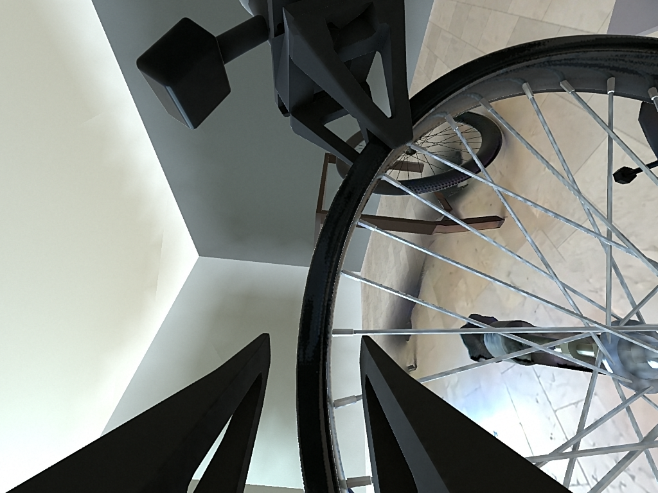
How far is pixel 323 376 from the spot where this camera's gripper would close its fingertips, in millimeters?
18

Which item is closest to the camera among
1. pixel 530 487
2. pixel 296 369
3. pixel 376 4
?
pixel 530 487

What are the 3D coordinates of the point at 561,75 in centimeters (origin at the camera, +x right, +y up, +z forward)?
(16.9, 12.5, 19.0)

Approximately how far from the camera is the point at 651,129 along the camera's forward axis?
0.813 ft

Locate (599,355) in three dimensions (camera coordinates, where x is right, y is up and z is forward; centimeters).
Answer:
(17.0, -6.9, 16.4)

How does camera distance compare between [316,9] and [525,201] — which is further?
[525,201]

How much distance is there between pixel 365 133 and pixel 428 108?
5.0cm

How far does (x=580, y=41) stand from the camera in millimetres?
177

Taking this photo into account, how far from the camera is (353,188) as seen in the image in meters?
0.141

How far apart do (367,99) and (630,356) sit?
0.220 meters

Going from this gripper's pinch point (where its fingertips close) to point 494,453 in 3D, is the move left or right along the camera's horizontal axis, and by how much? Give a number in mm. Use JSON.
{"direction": "right", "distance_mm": 34}

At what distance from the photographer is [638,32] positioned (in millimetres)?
409

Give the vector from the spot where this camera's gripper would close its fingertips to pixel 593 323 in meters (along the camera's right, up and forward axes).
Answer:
(0.130, 0.006, 0.014)

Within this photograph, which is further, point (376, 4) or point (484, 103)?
point (484, 103)

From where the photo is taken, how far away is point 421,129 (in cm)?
16.9

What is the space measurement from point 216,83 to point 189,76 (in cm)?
2.3

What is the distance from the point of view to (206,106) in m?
0.169

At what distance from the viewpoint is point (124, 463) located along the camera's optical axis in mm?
41

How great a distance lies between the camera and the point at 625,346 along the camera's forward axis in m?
0.161

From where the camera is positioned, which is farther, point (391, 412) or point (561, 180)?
point (561, 180)

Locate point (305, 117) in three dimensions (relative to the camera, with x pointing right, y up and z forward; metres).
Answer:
(-0.017, 0.095, 0.191)

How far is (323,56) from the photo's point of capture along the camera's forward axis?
0.435 ft

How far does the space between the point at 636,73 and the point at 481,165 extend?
0.459 ft

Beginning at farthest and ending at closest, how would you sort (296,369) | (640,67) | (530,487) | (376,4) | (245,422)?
(640,67) > (376,4) > (296,369) > (245,422) > (530,487)

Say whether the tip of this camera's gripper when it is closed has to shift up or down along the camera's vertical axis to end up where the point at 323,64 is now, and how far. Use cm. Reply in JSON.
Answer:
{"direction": "up", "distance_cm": 13.5}

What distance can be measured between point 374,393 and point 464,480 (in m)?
0.057

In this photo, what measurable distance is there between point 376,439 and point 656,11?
697 mm
